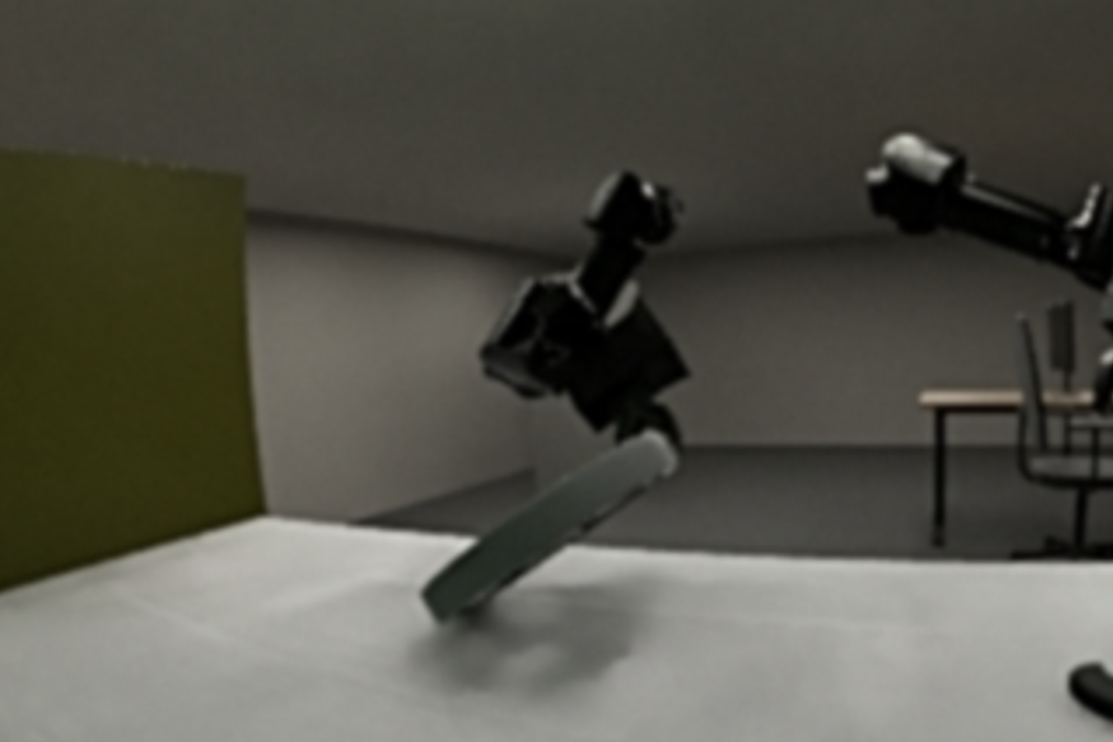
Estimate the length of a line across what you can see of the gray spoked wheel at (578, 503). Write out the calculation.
True size ≈ 26.2 cm
Edge pixels: (427, 605), (668, 444)
Size in pixels = √((668 − 427)² + (605 − 444)²) = 290 px
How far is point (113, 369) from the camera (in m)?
0.950
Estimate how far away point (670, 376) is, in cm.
69.9
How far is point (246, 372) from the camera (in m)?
1.239
